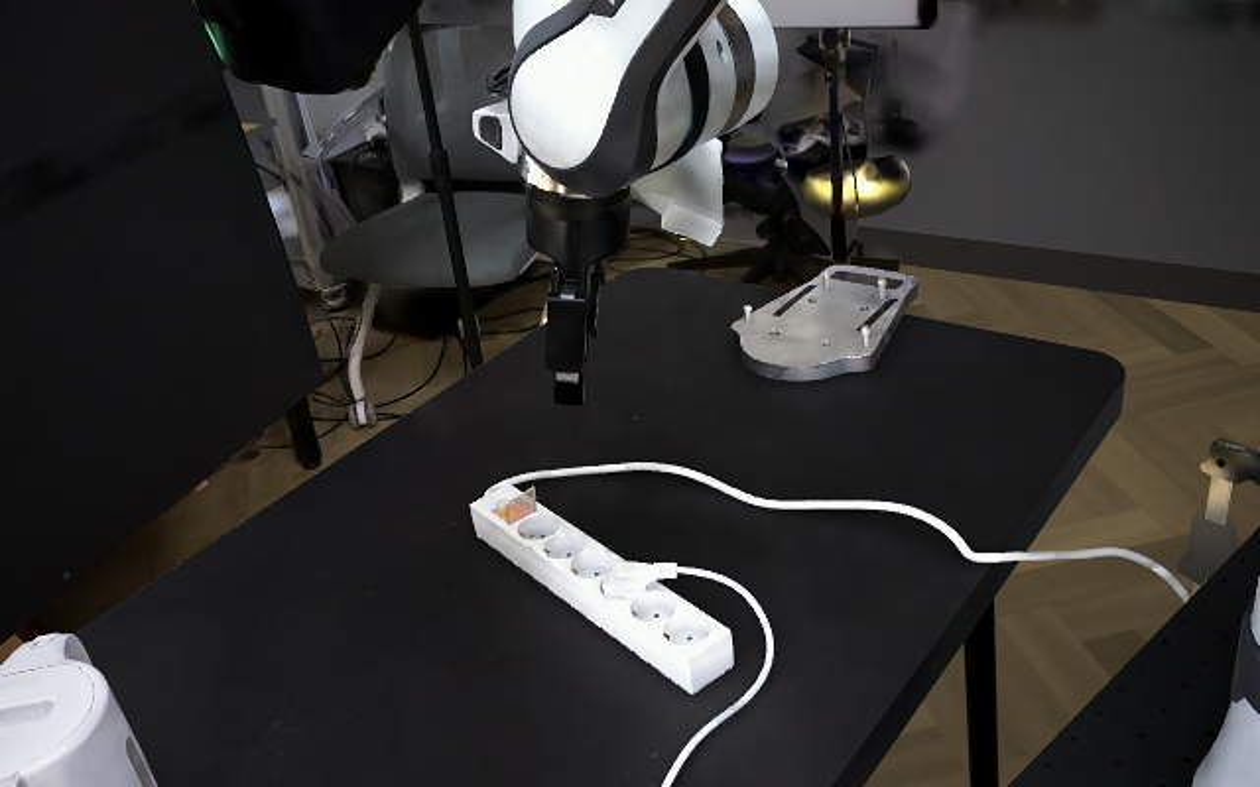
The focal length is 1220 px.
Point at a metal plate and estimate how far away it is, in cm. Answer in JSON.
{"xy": [837, 321], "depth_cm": 146.9}
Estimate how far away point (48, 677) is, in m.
0.82
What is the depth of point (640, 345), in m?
1.52
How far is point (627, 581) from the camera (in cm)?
103.8
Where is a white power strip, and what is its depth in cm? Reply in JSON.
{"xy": [654, 630], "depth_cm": 99.4}
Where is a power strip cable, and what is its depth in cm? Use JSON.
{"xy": [1038, 553], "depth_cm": 107.6}
